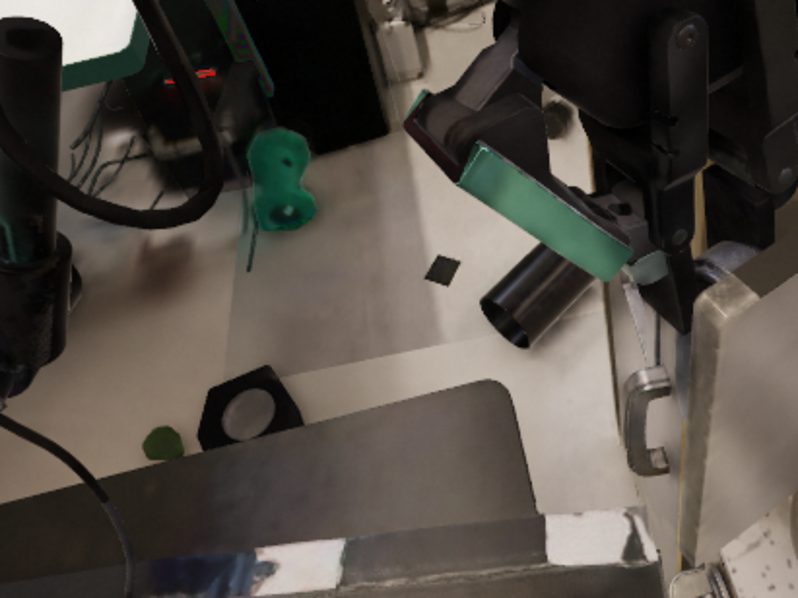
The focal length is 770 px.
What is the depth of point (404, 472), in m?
0.438
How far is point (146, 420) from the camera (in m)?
1.320
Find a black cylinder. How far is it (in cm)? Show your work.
Location: (534, 276)
Endpoints: (511, 270), (559, 317)
Apparent size = sqrt((559 - 511)^2 + (317 - 270)^2) = 67 px
True size: about 10.7 cm
Depth = focal length * true size / apparent size = 770 * 10.7 / 67 = 123.0 cm
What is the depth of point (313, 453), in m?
0.457
